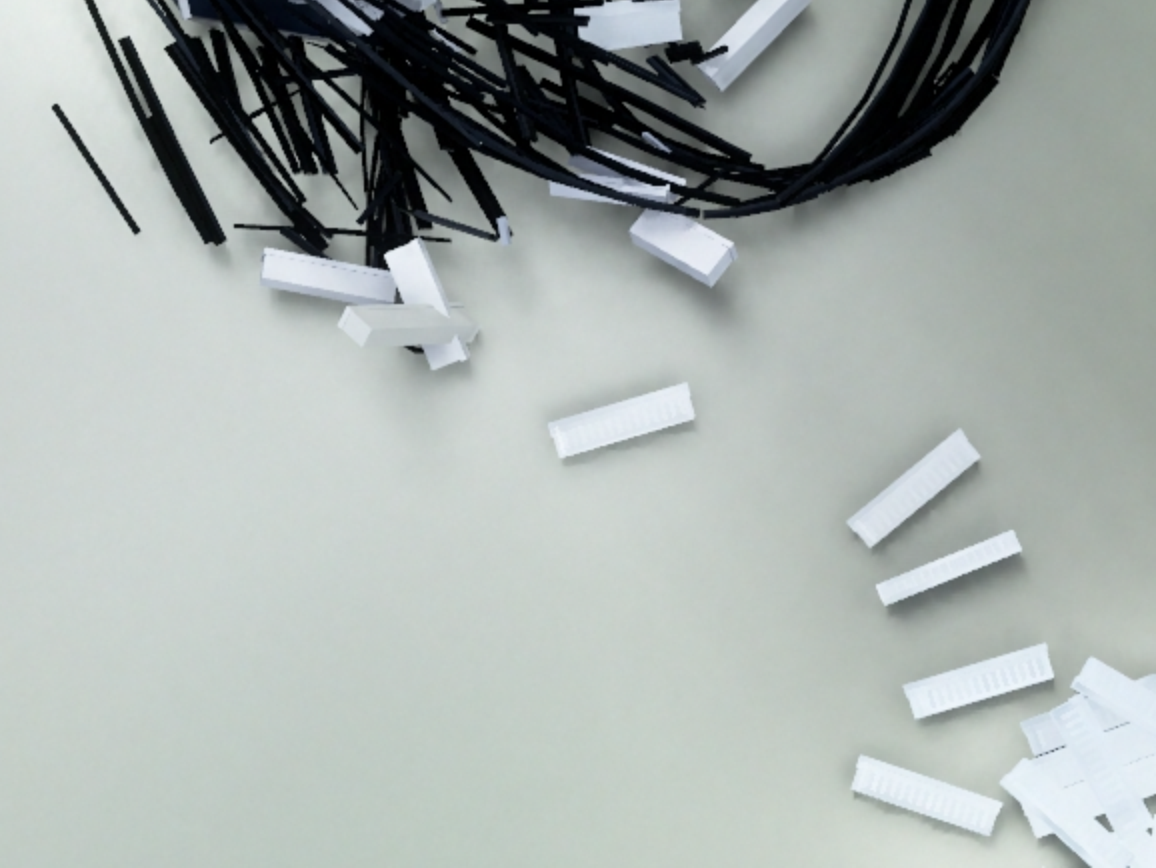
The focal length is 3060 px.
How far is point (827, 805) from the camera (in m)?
0.650
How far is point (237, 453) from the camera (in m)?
0.662
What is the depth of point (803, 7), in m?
0.662
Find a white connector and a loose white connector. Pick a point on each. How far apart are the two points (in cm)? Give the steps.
White connector: at (613, 417), depth ≈ 65.6 cm
Loose white connector: at (1101, 687), depth ≈ 64.1 cm
Offset across the image ≈ 11.6 cm
Depth offset = 65.6 - 64.1 = 1.5 cm
Distance = sqrt(offset across the image^2 + depth offset^2) = sqrt(11.6^2 + 1.5^2) = 11.7 cm
